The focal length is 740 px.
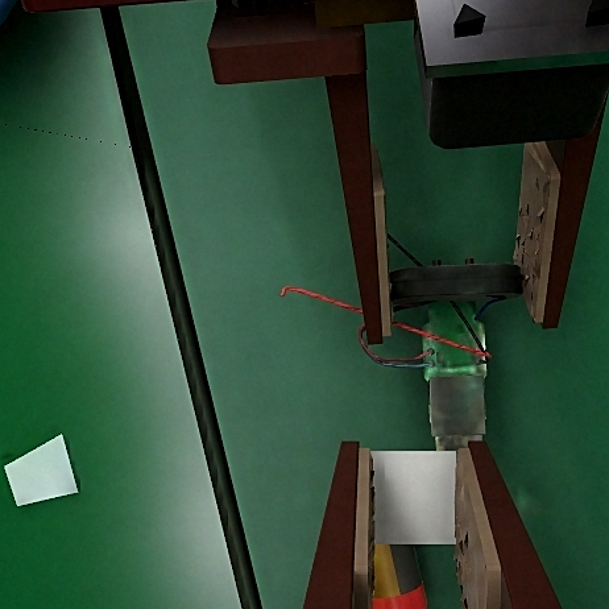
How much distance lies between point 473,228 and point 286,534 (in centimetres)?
10.5

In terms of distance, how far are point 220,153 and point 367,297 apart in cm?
8.5

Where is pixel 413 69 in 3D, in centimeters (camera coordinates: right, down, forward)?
(3.2, -6.9, 22.1)

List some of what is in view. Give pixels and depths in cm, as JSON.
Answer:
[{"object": "white paper scrap", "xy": [33, 473], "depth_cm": 21.9}]

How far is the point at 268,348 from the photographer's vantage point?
219 millimetres

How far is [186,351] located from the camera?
224 mm

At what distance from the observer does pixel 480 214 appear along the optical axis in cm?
21.6

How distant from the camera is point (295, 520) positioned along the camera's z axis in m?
0.21

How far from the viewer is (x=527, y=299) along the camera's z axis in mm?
171

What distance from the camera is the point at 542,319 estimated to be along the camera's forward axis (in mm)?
168

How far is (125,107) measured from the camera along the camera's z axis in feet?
0.76

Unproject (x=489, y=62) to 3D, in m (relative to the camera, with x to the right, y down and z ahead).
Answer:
(0.022, -0.029, 0.088)

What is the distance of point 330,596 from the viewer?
0.10 meters
